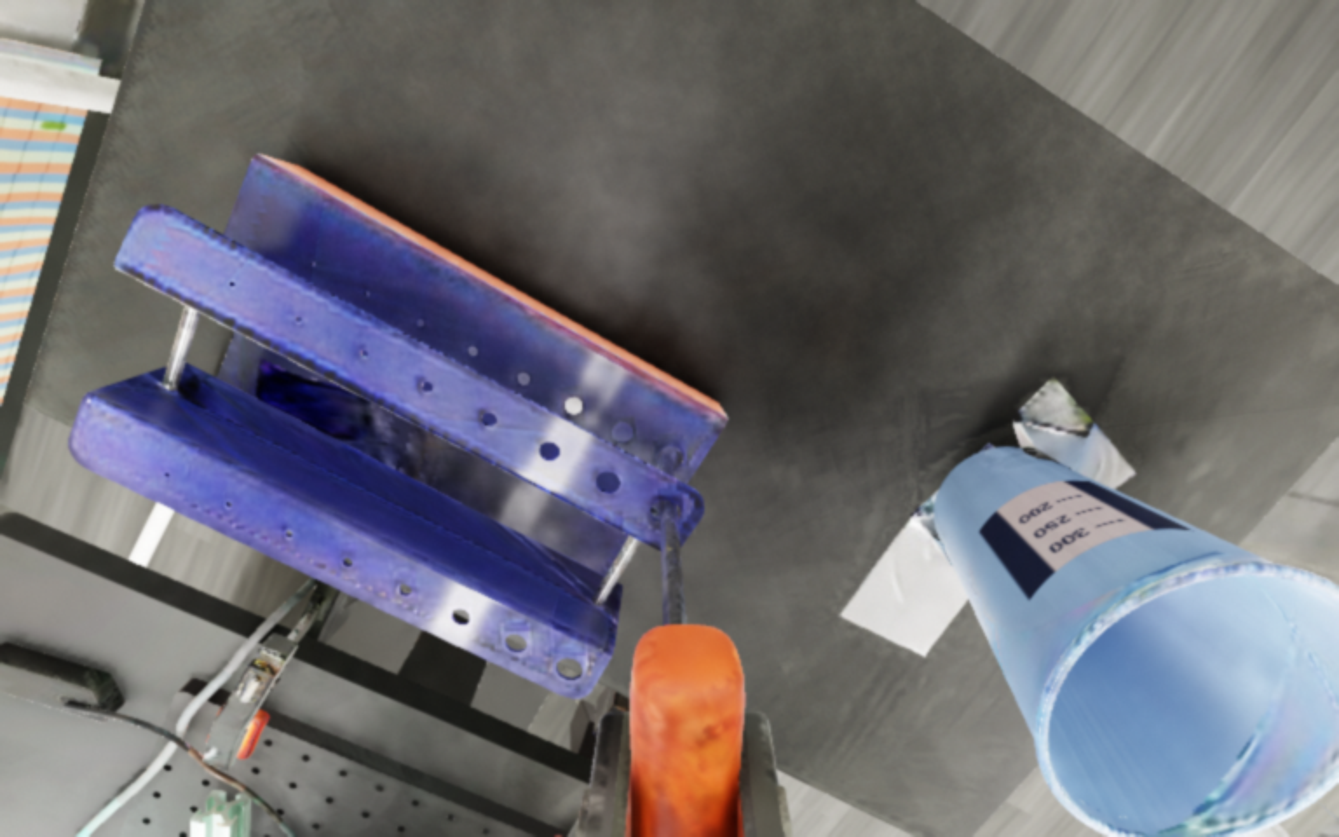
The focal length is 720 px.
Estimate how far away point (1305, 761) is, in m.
0.204
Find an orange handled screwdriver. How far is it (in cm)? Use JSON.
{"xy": [687, 696], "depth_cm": 10.6}
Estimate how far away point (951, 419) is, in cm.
30.8
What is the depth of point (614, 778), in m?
0.114
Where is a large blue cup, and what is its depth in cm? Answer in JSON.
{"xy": [1231, 700], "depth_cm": 22.7}
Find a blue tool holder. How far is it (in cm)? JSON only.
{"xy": [403, 461], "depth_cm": 31.7}
